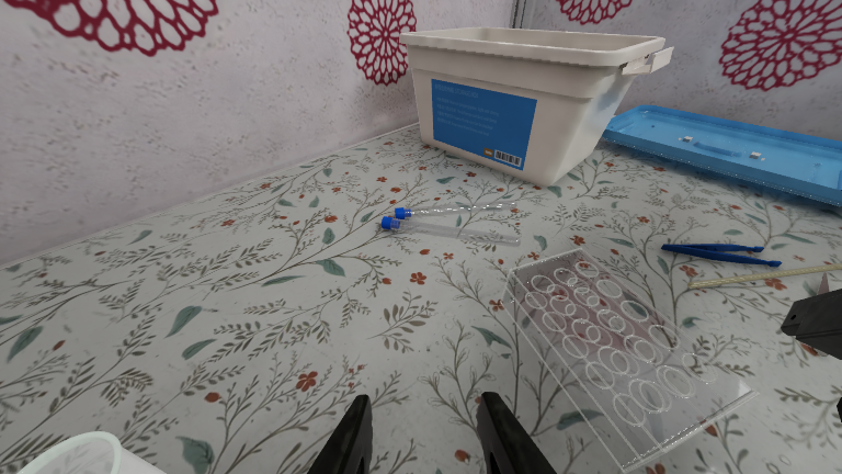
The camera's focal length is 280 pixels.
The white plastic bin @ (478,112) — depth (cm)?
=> 42.5 centimetres
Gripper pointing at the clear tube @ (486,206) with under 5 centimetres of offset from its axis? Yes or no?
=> no
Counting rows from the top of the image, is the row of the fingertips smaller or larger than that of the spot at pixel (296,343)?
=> larger
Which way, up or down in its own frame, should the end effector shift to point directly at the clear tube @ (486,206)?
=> down
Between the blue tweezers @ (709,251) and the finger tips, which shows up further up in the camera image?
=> the blue tweezers @ (709,251)
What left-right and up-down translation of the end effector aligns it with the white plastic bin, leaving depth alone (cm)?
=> right 8.9 centimetres, up 9.6 centimetres
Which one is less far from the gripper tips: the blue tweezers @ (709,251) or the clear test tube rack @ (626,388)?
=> the clear test tube rack
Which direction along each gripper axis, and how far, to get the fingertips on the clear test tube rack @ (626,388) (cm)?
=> right 11.4 centimetres, down 5.3 centimetres, forward 4.8 centimetres
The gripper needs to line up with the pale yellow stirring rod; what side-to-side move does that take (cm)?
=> right 31.4 centimetres
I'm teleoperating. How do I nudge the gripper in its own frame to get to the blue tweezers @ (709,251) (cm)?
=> right 30.5 centimetres, down 4.2 centimetres, forward 20.1 centimetres
